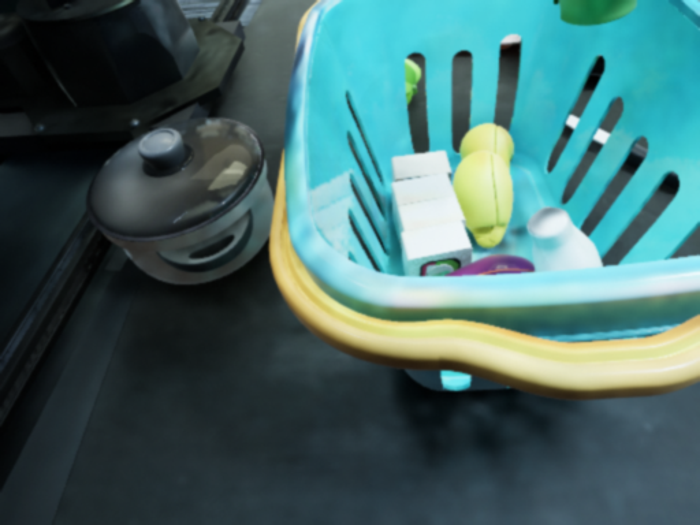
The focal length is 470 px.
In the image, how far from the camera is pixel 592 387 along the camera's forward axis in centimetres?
12.0

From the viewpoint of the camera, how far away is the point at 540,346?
127mm

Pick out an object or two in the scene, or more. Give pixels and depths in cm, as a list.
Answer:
- white sushi slice (421, 219): 28.2 cm
- lidded pot (174, 178): 28.7 cm
- toy produce (484, 159): 28.4 cm

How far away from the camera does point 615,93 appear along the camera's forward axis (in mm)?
261

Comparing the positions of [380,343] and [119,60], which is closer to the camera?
[380,343]

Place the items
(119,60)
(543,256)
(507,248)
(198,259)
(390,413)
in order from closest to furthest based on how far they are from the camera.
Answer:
(543,256)
(390,413)
(198,259)
(507,248)
(119,60)

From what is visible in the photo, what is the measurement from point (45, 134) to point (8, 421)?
0.243 metres

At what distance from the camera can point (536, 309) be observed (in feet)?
0.452

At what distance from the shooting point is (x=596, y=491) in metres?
0.217

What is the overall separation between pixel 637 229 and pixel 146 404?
12.67 inches

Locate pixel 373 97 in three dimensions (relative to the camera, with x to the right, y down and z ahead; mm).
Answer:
(16, -112, 321)

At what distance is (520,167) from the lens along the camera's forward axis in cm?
35.1

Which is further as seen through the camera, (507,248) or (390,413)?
(507,248)

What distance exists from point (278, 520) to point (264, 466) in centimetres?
2.7

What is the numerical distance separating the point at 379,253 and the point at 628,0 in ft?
0.534

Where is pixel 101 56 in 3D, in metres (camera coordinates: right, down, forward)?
(-0.201, -0.167, 0.385)

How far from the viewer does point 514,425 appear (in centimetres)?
24.0

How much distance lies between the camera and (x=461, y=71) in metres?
0.445
